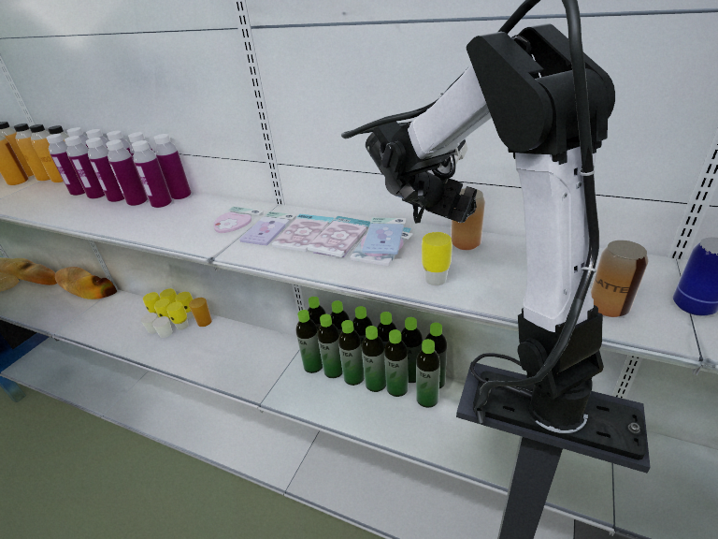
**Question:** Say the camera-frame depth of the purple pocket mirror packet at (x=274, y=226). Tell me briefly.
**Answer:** 1052 mm.

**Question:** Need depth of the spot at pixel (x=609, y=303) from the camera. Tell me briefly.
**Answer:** The spot at pixel (x=609, y=303) sits about 710 mm away.

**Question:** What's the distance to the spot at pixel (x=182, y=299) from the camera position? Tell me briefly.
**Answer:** 1549 mm from the camera.

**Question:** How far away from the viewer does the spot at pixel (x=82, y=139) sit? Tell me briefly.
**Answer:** The depth is 1301 mm.

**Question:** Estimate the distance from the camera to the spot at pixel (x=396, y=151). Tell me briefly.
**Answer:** About 622 mm.

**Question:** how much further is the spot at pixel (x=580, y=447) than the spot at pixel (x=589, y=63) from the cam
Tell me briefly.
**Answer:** The spot at pixel (x=580, y=447) is farther by 115 mm.

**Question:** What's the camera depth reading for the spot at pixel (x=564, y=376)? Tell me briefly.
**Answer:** 515 mm, roughly.

